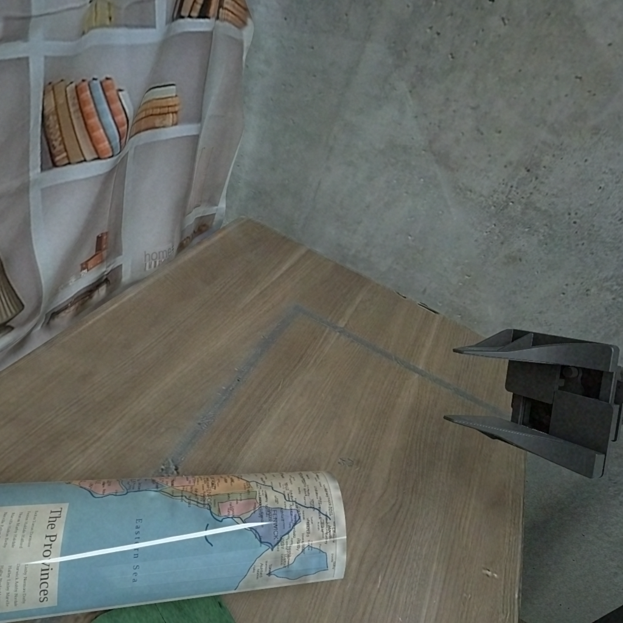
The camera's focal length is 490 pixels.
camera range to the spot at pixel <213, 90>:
864 millimeters
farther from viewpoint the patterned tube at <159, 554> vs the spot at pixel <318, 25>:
the spot at pixel <318, 25>
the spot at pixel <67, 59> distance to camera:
550 millimeters
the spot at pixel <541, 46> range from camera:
787 millimeters
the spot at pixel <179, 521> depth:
459 millimeters
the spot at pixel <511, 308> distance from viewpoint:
1026 millimeters
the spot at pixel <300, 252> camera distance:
1110 millimeters
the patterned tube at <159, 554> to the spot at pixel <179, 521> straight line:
32 millimeters
